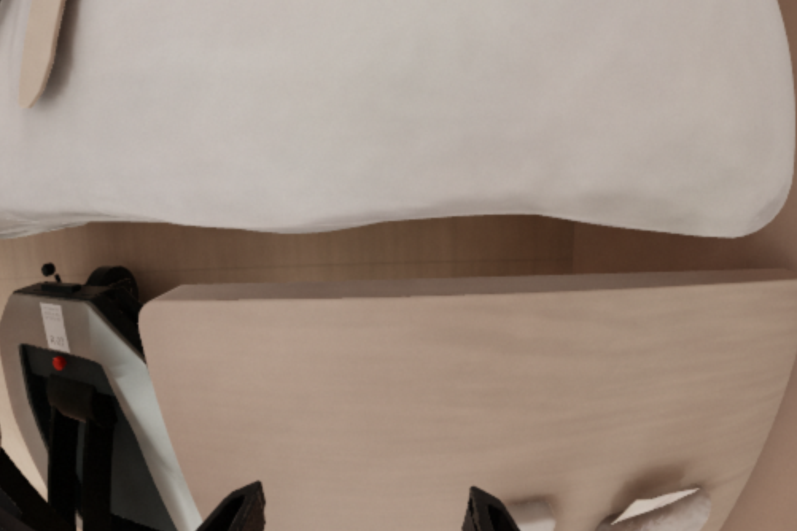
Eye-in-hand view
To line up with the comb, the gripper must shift left.
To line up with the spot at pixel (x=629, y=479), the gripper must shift right.
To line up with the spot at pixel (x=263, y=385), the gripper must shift left.
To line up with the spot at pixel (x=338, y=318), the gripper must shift left.
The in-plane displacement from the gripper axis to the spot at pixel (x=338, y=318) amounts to 1.9 cm left and 1.8 cm up.
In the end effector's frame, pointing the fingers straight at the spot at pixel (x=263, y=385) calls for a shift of 6.1 cm left and 2.1 cm down.
